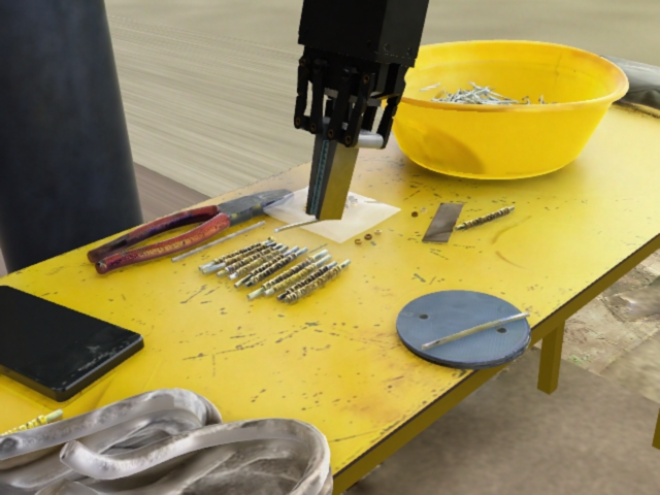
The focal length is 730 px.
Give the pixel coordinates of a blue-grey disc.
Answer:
(468, 306)

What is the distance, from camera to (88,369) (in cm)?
45.3

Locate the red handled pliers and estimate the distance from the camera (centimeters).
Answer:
(106, 263), 57.6 centimeters

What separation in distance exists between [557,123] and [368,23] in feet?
0.81

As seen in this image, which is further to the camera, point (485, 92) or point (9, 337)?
point (485, 92)

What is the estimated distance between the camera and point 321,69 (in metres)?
0.55

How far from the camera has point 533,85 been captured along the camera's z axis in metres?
0.85

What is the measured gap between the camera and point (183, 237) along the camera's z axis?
1.985 ft

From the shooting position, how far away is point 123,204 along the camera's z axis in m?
0.78

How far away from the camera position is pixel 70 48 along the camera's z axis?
0.68 metres

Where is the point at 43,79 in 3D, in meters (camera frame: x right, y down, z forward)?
(-0.266, -0.156, 0.674)

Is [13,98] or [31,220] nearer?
[13,98]

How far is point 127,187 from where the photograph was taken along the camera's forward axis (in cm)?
78.0

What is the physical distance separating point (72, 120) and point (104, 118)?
36 millimetres

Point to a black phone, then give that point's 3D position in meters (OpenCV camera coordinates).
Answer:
(81,347), at (-0.163, 0.065, 0.476)

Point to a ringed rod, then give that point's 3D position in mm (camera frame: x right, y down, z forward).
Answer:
[250,267], at (-63, 16, 569)

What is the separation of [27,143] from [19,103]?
0.04m

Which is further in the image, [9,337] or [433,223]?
[433,223]

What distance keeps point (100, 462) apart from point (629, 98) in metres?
0.79

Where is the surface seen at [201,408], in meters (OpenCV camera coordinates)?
(-0.073, 0.091, 0.410)

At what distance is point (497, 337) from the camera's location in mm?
469
